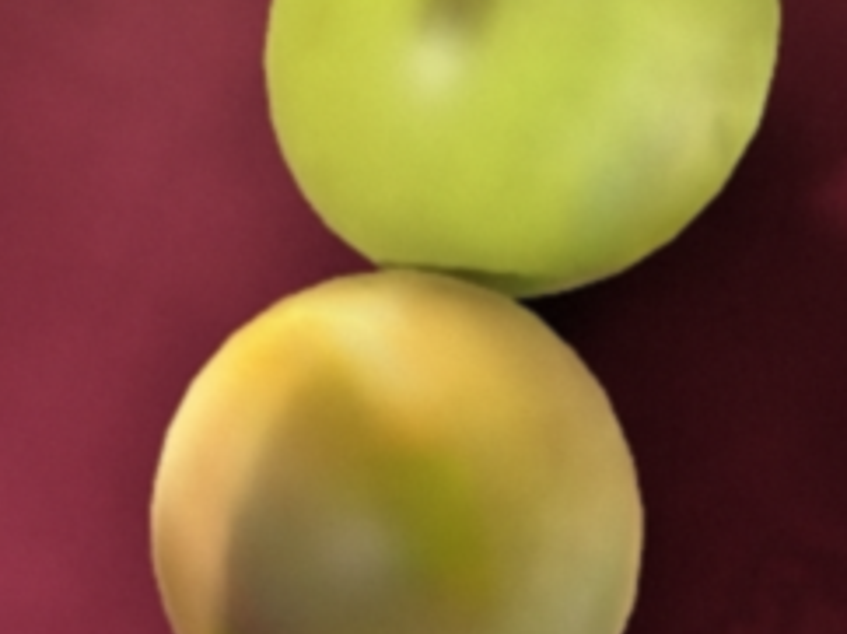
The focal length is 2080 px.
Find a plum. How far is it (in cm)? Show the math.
Location: (351, 492)
Edges: (171, 620), (622, 434)
Size in pixels = √((622 − 171)² + (620 − 434)²) = 488 px
Real size ≈ 2.9 cm
Depth = focal length × real size / size in pixels = 2080 × 2.9 / 488 = 12.4 cm
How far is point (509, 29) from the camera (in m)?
0.115
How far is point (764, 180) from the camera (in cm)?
14.7
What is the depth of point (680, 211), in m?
0.126
